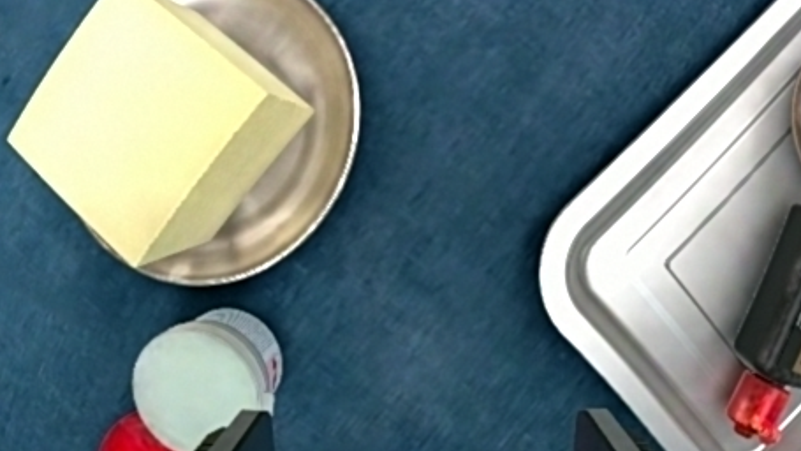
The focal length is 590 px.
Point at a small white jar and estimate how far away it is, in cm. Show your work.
Pixel: (250, 326)
Edge pixels: (214, 310), (281, 372)
Apparent size = √((281 - 214)² + (372 - 310)²) = 91 px
True size ≈ 3.9 cm
Distance = focal length · true size / apparent size = 590 · 3.9 / 91 = 25.3 cm
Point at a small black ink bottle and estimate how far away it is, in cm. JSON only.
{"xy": [782, 328], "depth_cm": 21.3}
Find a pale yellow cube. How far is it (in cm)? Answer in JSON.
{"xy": [150, 127], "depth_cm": 16.6}
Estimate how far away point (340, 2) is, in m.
0.23
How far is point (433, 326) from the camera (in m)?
0.25
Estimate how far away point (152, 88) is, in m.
0.16
